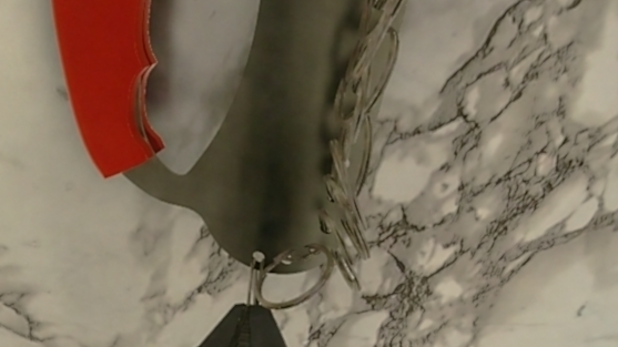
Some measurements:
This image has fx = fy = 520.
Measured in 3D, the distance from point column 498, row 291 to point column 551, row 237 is 3.4 cm.
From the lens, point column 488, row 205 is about 20.8 cm away.
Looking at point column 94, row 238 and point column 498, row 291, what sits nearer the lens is point column 94, row 238.
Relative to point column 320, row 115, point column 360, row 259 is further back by 8.4 cm.
